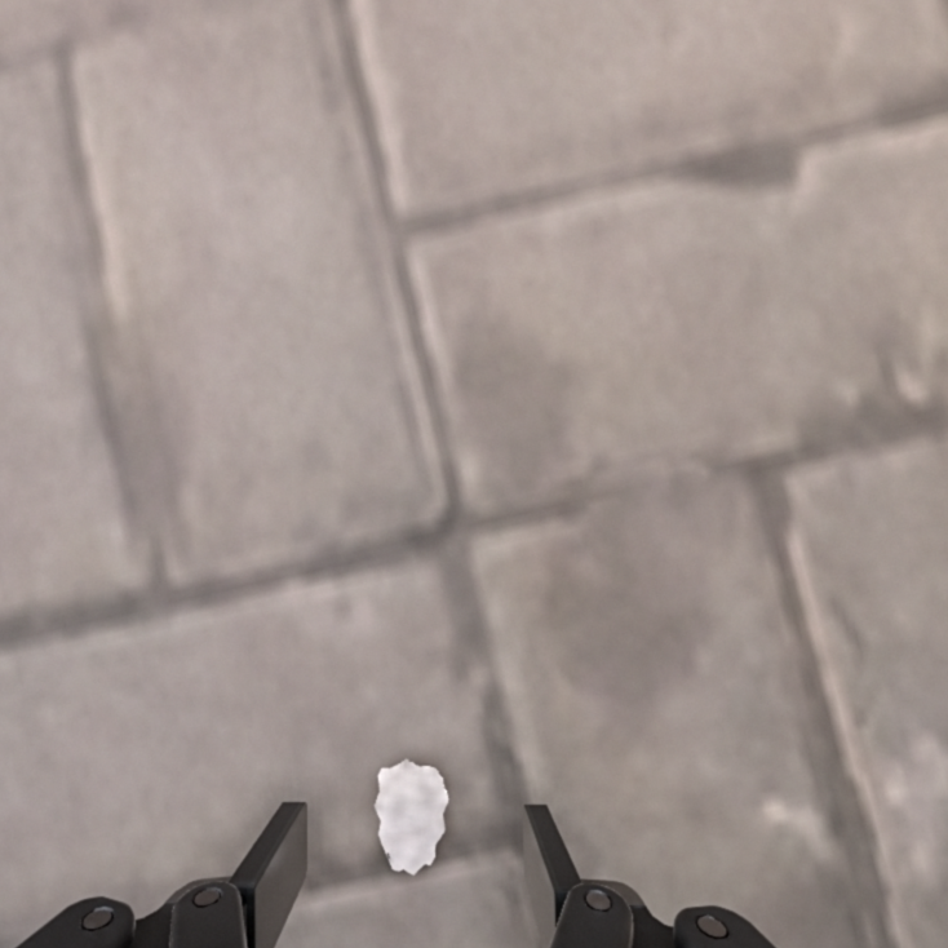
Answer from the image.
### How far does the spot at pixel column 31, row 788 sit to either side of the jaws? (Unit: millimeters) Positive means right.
-128

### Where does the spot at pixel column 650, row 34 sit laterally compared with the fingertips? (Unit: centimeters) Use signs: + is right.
7.8

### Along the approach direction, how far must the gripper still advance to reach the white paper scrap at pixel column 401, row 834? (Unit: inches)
0.4

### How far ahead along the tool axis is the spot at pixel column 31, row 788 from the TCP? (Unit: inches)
0.4

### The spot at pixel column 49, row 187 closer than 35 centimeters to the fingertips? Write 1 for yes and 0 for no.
1

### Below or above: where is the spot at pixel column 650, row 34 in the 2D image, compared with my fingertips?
above

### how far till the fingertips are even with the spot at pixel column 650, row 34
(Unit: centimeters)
1.2

